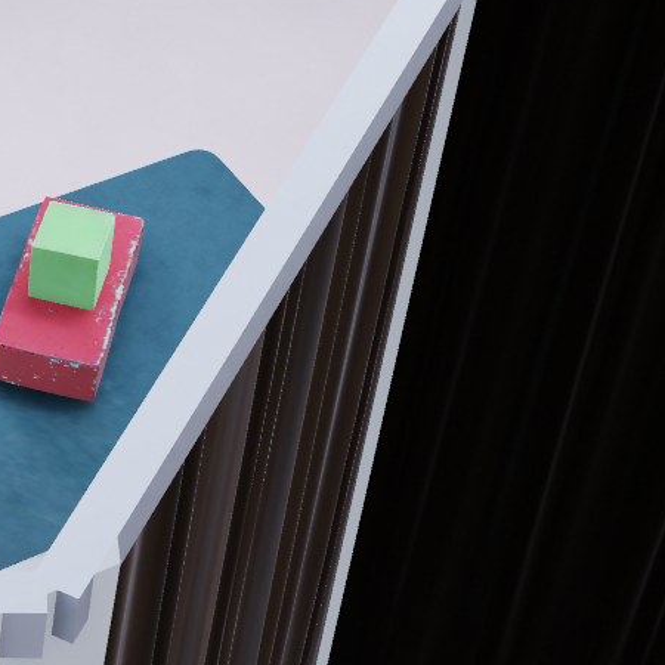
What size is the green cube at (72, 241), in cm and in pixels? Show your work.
Actual size ≈ 9.9 cm
Edges: (60, 303), (80, 207)
Size in the image = √((80 − 60)² + (303 − 207)²) = 98 px
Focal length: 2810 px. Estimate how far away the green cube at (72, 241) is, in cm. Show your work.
Depth = focal length × actual size ÷ size in the image = 2810 × 9.9 ÷ 98 = 283.9 cm
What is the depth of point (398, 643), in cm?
220.0
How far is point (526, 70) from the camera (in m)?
1.778
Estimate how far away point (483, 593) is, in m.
2.159
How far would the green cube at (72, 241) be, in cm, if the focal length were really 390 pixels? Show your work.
Depth = focal length × actual size ÷ size in the image = 390 × 9.9 ÷ 98 = 39.4 cm
